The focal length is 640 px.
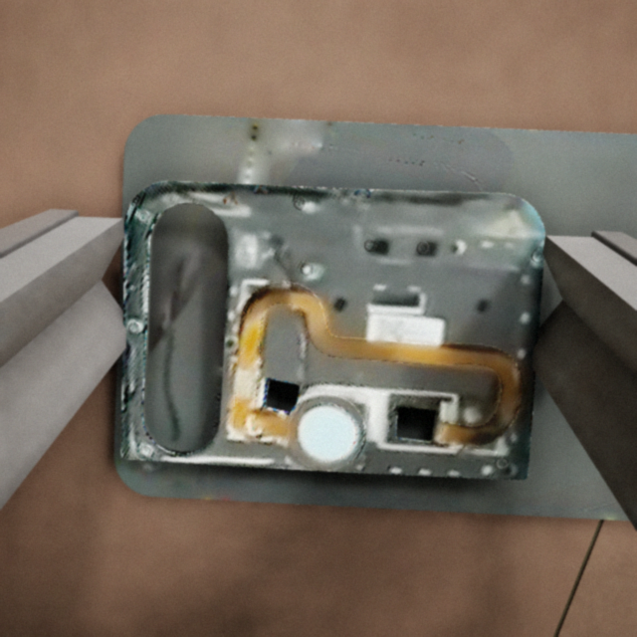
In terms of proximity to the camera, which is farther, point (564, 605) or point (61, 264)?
point (564, 605)

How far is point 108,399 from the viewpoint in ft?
0.40

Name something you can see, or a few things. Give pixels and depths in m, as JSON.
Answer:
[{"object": "phone board cover", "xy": [308, 257], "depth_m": 0.105}]

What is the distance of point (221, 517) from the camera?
12.1 cm

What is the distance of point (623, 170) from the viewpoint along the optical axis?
0.378 ft

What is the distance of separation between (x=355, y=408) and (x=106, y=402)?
0.158 ft

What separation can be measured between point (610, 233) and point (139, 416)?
82mm

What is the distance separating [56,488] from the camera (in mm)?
121

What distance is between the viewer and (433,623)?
12.1 centimetres

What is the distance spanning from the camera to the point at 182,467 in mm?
119

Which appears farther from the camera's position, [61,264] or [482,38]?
[482,38]

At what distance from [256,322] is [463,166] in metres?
0.05

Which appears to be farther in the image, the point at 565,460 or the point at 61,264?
the point at 565,460

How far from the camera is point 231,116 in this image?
0.381 ft

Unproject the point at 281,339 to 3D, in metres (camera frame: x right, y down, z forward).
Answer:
(-0.006, 0.004, 0.106)

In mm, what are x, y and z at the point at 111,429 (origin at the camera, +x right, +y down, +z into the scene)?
(-39, 21, 121)

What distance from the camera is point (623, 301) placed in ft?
0.24
